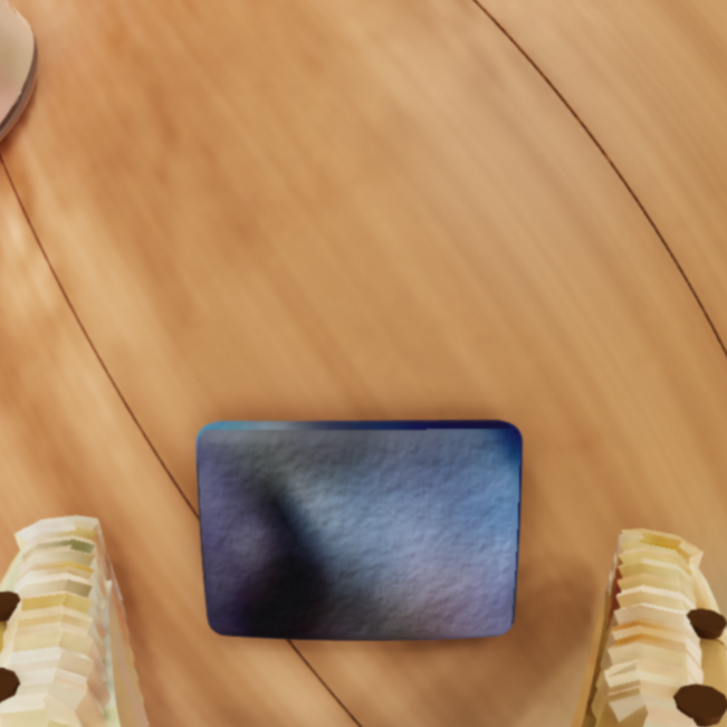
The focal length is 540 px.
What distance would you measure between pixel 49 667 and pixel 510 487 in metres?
0.102

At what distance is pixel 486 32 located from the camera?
0.479ft

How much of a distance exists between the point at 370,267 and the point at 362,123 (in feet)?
0.142

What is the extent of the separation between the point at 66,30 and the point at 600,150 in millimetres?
184

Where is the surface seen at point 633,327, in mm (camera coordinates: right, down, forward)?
(77, -11, 141)

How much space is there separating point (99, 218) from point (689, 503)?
0.196m

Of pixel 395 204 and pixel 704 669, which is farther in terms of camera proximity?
pixel 395 204

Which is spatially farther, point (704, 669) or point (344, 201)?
point (344, 201)

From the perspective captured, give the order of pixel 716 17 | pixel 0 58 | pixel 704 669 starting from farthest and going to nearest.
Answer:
pixel 716 17, pixel 0 58, pixel 704 669

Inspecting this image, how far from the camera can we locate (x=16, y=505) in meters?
0.141

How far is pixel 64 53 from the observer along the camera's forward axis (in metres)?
0.148

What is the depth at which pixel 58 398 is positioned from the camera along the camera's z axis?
0.143 metres

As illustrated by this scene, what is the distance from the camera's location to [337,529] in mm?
122

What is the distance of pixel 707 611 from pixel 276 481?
0.094 meters

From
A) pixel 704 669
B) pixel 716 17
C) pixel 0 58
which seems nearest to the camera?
pixel 704 669

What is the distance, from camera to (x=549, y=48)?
0.477 feet

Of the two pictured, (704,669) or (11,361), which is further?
(11,361)

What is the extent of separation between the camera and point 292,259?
14.3cm

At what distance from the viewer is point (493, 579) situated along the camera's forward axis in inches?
4.77

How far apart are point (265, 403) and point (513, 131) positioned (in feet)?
0.343

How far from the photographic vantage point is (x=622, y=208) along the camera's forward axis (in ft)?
0.469

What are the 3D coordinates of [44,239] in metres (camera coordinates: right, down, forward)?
(-0.098, -0.040, 0.145)

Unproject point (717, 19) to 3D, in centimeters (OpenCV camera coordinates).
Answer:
(13.2, -13.3, 14.6)
